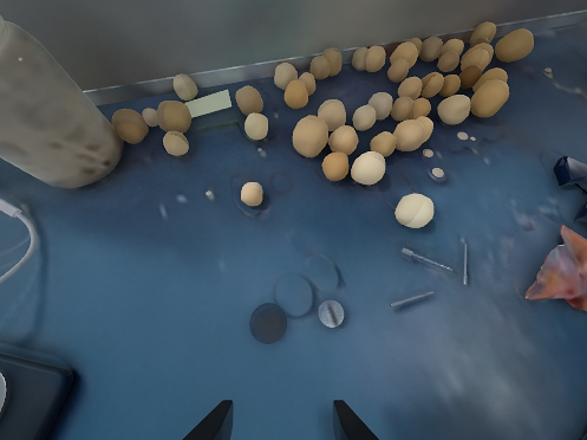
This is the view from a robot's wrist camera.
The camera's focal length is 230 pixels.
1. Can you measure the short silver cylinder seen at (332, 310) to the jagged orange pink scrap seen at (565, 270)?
19.5 cm
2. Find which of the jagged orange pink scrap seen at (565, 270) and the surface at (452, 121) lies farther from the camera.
the surface at (452, 121)
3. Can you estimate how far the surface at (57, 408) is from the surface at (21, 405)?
2.1 cm
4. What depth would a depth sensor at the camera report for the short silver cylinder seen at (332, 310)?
18.3 cm
